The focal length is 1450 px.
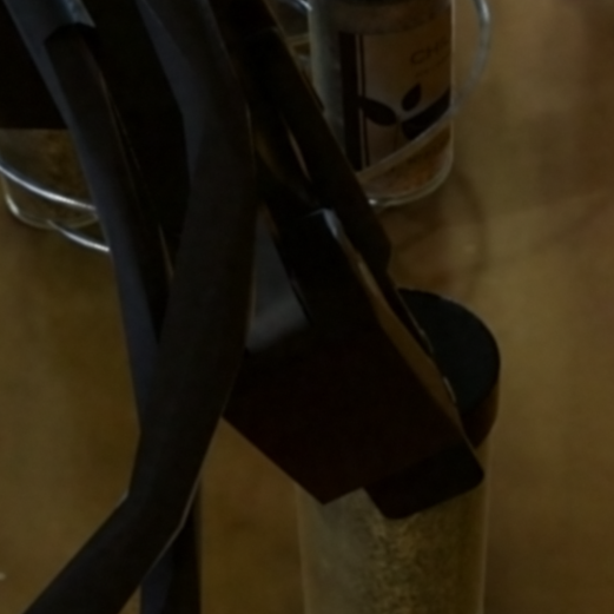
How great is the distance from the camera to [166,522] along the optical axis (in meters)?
0.103

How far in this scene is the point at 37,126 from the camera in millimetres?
204

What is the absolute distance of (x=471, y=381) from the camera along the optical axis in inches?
11.52

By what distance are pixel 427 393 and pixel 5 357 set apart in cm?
26.5

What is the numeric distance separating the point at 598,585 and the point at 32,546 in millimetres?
154

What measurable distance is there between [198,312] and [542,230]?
382mm

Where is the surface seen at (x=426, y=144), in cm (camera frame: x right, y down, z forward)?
(3.6, -5.0, 45.6)

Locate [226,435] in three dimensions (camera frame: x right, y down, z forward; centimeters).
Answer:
(-2.4, 3.8, 42.6)

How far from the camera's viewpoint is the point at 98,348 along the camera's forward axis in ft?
1.496

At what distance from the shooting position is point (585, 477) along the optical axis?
1.329 feet

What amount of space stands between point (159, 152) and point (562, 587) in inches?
8.56

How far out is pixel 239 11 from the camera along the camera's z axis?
0.806ft

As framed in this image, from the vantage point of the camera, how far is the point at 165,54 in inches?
4.53

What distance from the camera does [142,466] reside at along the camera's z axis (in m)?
0.104

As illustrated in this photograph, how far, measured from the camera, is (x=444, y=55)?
440 millimetres

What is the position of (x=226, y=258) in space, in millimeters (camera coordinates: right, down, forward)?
(-6, -4, 107)
